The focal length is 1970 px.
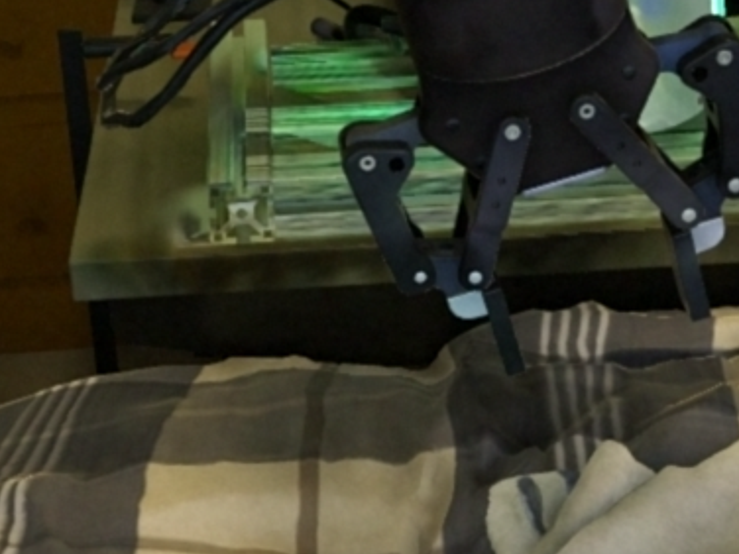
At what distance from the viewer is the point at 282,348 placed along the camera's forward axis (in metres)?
1.19

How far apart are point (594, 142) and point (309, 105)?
596 millimetres

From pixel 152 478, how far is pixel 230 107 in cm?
33.6

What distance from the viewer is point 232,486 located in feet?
3.13

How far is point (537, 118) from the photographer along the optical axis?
25.86 inches

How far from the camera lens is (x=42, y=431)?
1.07 m

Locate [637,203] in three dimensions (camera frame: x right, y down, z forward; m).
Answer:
(0.157, -0.043, 1.151)

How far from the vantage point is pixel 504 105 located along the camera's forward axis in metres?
0.65

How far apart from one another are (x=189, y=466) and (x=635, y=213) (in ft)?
1.07

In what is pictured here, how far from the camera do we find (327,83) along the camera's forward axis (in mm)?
1317

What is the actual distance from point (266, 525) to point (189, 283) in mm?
247

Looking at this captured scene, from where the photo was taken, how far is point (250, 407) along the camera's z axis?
1.06m

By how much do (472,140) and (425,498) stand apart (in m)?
0.33

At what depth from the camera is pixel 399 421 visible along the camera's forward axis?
3.328ft

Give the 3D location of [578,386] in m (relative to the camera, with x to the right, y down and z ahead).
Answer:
(0.110, 0.057, 1.038)

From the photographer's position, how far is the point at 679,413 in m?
0.97

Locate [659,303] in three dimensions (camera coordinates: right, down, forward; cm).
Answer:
(17.5, 1.6, 118.8)
